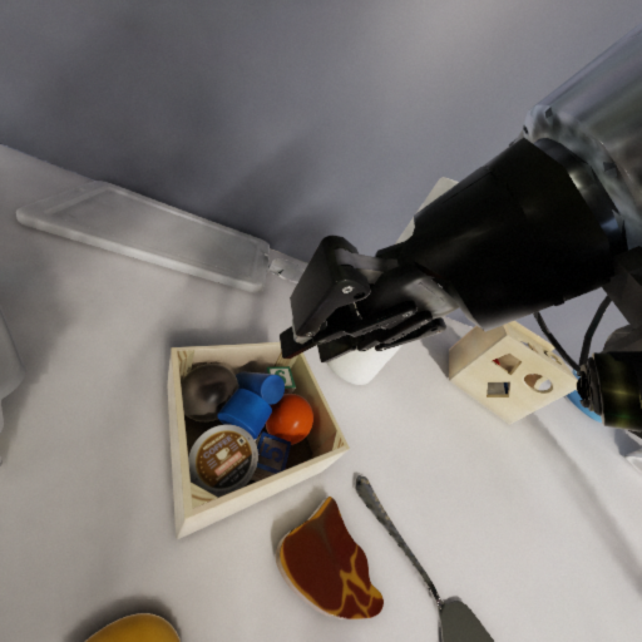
Looking at the spot at pixel 304,385 and the clear plastic lid at 109,205, the camera sits closer to the spot at pixel 304,385.
In camera coordinates, the blue block at 248,409 has a depth of 20.7 centimeters.
Of the wooden shape sorter cube at 526,361 and the blue cylinder at 258,383, the one in front from the camera's view is the blue cylinder.
Between the spot at pixel 557,335 and the cake server at 453,613, the greater distance from the camera belongs to the spot at pixel 557,335.
